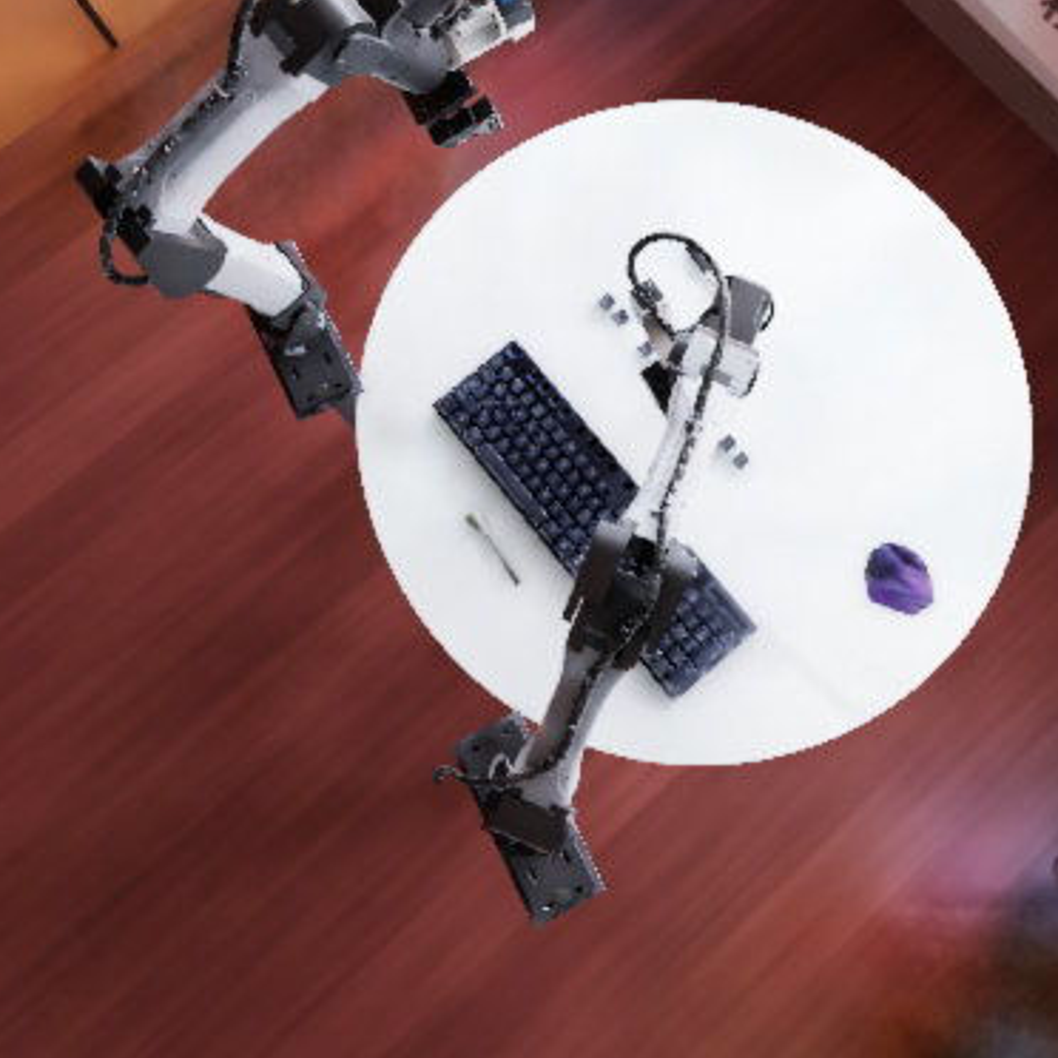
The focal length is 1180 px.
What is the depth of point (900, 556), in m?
1.367
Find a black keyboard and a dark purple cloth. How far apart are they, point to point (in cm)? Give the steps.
Black keyboard: pixel (544, 473), depth ≈ 137.0 cm
Dark purple cloth: pixel (900, 584), depth ≈ 136.0 cm
Difference in the image plane ≈ 42.8 cm
Depth difference = 137.0 − 136.0 = 1.0 cm
Total distance = √(difference in the image plane² + depth difference²) = √(42.8² + 1.0²) = 42.8 cm
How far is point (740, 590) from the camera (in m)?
1.370
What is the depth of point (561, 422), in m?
1.389
